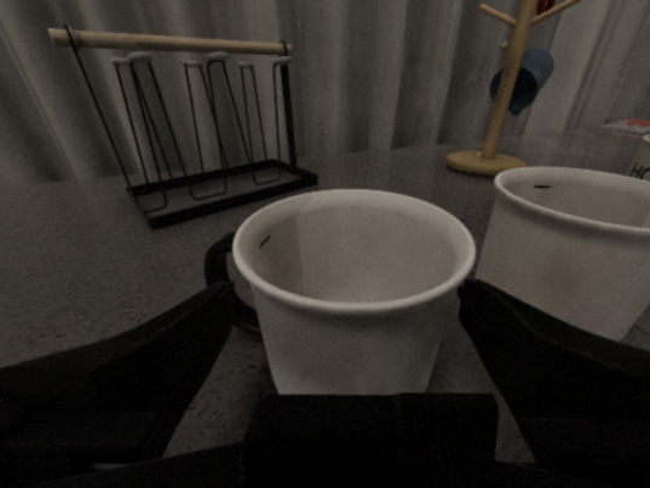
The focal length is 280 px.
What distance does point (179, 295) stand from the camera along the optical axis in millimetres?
219

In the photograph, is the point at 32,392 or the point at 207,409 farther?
the point at 207,409

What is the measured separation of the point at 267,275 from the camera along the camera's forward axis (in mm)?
144

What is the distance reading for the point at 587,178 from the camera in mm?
180

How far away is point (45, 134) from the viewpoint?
494 millimetres

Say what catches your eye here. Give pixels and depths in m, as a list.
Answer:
- black wire cup rack (182,43): 0.314 m
- flat white packet (639,127): 0.741 m
- white cup (395,266): 0.167 m
- wooden mug tree (523,21): 0.379 m

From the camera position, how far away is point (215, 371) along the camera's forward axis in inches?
6.38

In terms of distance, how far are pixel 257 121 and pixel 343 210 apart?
48.0 centimetres

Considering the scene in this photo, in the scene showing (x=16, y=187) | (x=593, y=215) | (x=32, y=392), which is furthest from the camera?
(x=16, y=187)

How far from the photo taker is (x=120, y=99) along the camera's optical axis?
472 millimetres

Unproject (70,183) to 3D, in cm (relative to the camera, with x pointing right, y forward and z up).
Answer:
(-39.2, 46.2, 9.3)

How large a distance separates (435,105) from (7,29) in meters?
0.713

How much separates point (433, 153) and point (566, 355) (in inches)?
23.17

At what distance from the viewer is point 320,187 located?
42.0 cm

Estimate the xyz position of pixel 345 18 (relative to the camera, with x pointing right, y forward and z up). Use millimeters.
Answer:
(41, 530, 420)

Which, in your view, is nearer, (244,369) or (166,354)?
(166,354)

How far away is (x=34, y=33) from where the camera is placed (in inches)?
16.05

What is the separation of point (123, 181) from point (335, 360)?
50.8 centimetres
